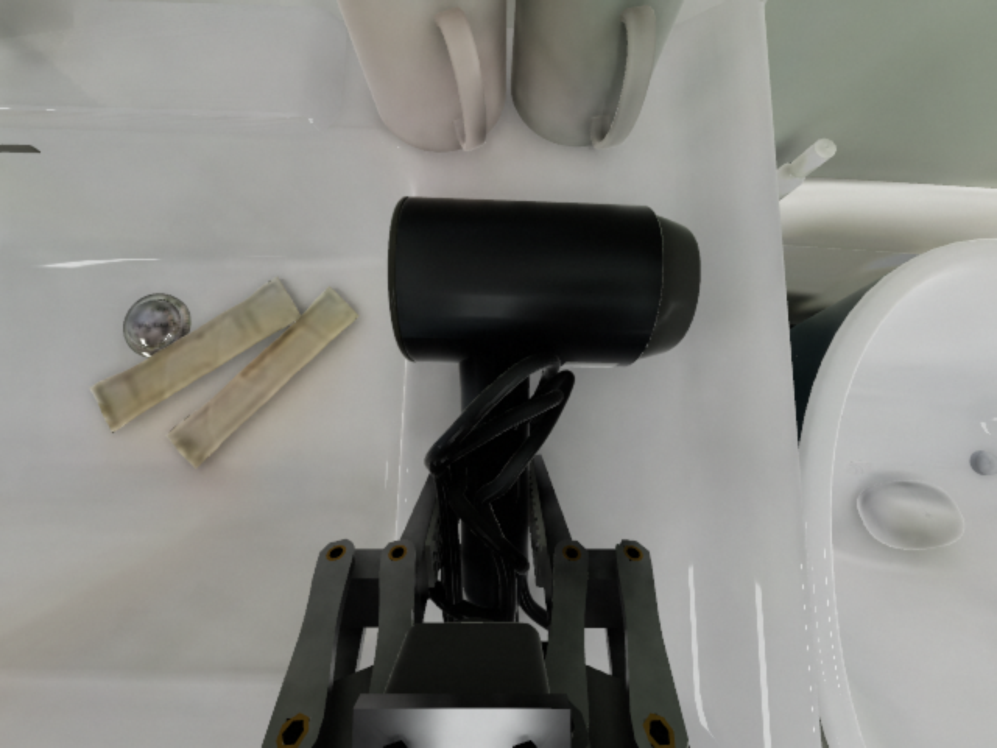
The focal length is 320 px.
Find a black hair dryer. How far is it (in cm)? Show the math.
Location: (550, 261)
Edges: (389, 303), (694, 314)
Apparent span = √((694 − 389)² + (314 − 303)²) = 305 px
Actual span ≈ 11.6 cm
Depth = focal length × actual span ÷ apparent span = 320 × 11.6 ÷ 305 = 12.2 cm
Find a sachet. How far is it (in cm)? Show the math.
Location: (200, 444)
Edges: (179, 453), (345, 301)
Apparent span = √((345 − 179)² + (453 − 301)²) = 225 px
Actual span ≈ 21.1 cm
Depth = focal length × actual span ÷ apparent span = 320 × 21.1 ÷ 225 = 30.0 cm
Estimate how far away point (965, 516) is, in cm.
81.3
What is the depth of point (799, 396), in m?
0.302
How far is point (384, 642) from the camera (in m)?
0.082
